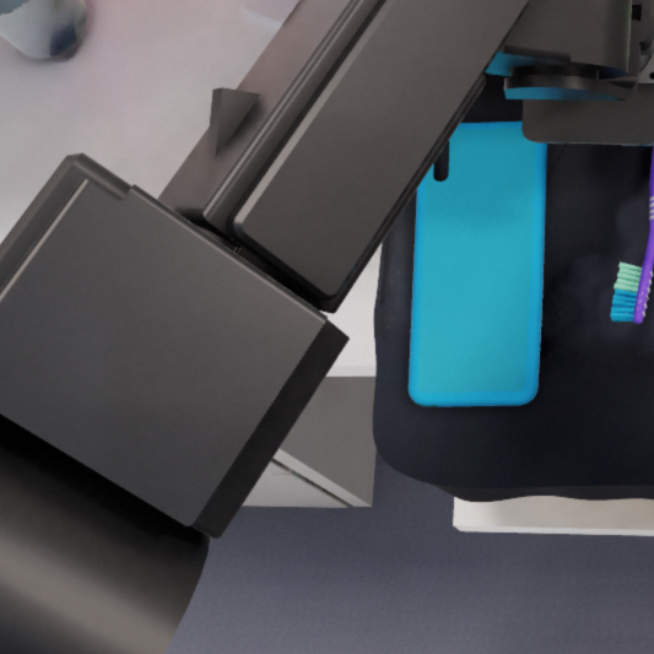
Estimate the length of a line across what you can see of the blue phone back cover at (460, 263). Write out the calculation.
Actual size: about 7.0 cm
Edge pixels: (413, 261), (543, 267)
Size in the image = sqrt((543 - 413)^2 + (267 - 261)^2) = 130 px
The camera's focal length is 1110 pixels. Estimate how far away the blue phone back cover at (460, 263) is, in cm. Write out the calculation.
Depth = focal length * actual size / size in the image = 1110 * 7.0 / 130 = 59.8 cm
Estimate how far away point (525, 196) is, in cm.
59.9
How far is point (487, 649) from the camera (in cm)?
139.3
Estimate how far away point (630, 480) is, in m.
0.541
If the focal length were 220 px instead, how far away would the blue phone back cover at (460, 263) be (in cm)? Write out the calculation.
Depth = focal length * actual size / size in the image = 220 * 7.0 / 130 = 11.8 cm
